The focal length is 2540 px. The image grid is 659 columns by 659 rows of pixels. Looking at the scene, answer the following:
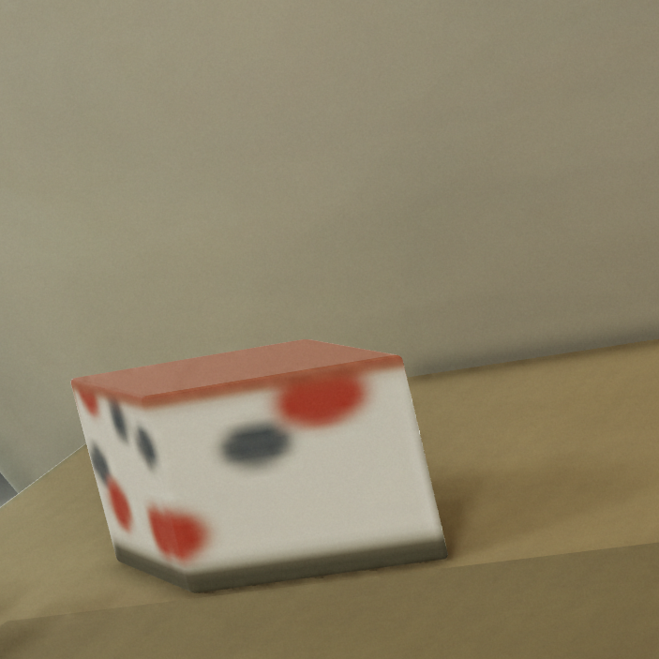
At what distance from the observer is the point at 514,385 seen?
780mm

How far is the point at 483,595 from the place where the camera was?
0.570 metres

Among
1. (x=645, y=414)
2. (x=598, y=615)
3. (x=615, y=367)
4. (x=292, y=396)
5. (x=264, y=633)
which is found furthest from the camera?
(x=615, y=367)

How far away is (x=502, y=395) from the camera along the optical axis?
0.772 m

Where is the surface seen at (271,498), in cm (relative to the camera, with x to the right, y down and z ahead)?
(-1.4, 4.2, 62.8)

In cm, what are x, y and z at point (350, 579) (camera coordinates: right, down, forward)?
(0.5, 6.0, 60.6)

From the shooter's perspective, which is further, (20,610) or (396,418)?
(20,610)

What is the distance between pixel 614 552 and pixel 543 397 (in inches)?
7.12

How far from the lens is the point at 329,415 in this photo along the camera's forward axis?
618mm

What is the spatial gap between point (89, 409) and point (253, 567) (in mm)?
68

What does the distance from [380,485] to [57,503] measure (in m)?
0.178

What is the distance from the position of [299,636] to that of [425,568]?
0.056 metres

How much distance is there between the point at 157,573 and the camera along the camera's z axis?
660mm

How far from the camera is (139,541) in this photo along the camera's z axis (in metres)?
0.666

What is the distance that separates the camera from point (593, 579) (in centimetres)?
56.3

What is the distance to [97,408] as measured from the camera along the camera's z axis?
0.663 metres

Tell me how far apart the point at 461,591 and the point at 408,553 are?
4.6 cm

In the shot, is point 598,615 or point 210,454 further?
point 210,454

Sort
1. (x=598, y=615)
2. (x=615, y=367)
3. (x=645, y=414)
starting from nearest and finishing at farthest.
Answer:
(x=598, y=615)
(x=645, y=414)
(x=615, y=367)

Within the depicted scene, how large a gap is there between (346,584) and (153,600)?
6.5 centimetres

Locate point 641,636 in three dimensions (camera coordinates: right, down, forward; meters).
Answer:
(0.064, 0.063, 0.520)

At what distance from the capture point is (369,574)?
0.624m

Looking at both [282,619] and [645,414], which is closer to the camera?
[282,619]
